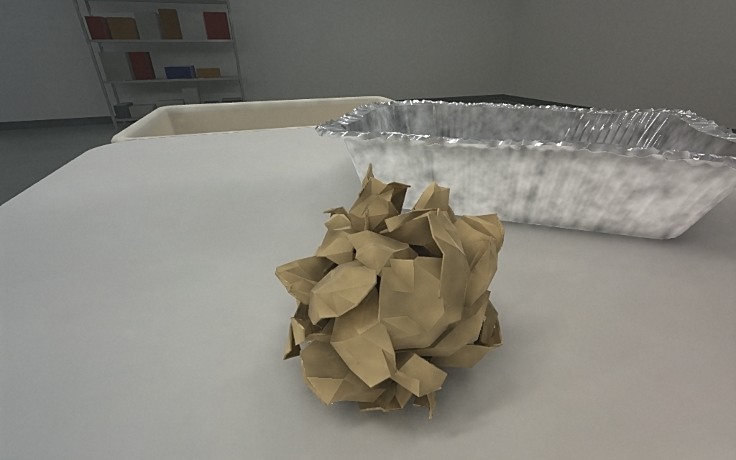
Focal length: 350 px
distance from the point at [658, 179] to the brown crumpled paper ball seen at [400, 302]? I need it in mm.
About 158 mm.

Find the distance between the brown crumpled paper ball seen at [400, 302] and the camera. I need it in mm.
About 76 mm.

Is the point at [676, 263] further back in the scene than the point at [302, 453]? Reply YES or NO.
YES.

